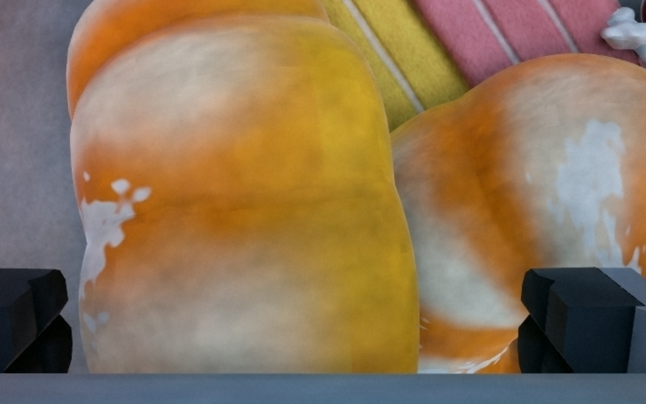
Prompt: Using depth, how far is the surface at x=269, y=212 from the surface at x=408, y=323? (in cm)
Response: About 2.2 cm, straight-line.

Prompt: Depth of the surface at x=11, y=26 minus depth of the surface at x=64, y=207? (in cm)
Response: Looks like -2.9 cm.

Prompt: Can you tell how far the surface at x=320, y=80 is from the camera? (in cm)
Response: Approximately 7.9 cm.

